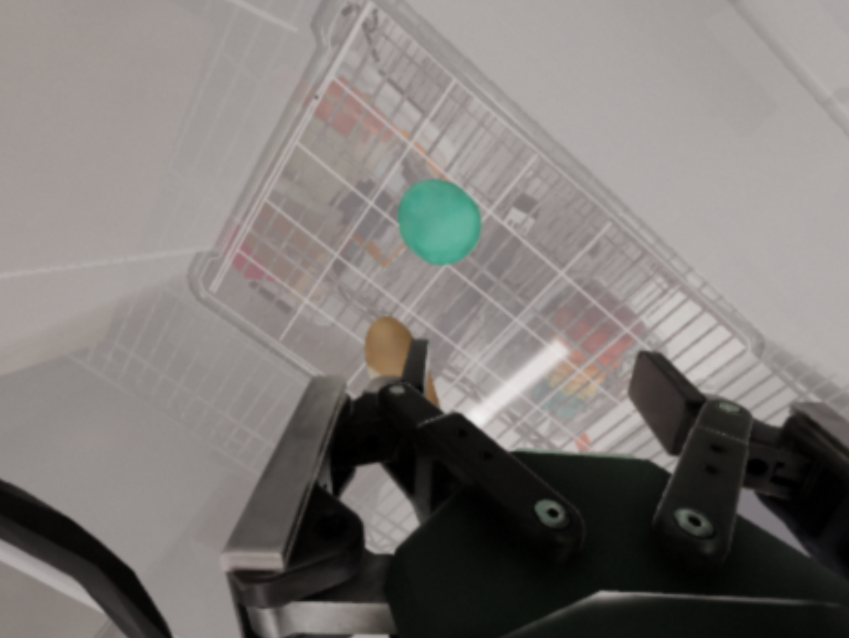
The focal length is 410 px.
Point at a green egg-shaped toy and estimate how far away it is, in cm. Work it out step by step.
Location: (437, 218)
Endpoints: (405, 188), (470, 253)
Size in pixels = √((470 - 405)² + (253 - 188)²) = 92 px
True size ≈ 7.0 cm
Distance from the camera = focal length × true size / size in pixels = 410 × 7.0 / 92 = 31.2 cm
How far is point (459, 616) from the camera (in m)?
0.064
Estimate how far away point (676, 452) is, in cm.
13.2
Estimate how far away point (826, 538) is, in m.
0.099
